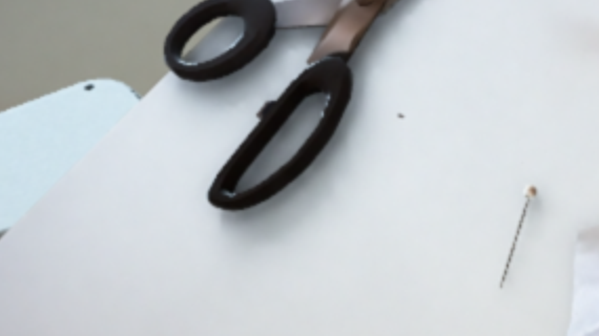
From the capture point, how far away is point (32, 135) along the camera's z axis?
1.16 meters

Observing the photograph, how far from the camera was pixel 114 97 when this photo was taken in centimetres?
121.3

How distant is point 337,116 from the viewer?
467 millimetres

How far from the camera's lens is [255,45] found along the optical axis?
0.50m

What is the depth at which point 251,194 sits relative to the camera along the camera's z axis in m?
0.46

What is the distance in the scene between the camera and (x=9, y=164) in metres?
1.13

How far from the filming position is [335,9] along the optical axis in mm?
494
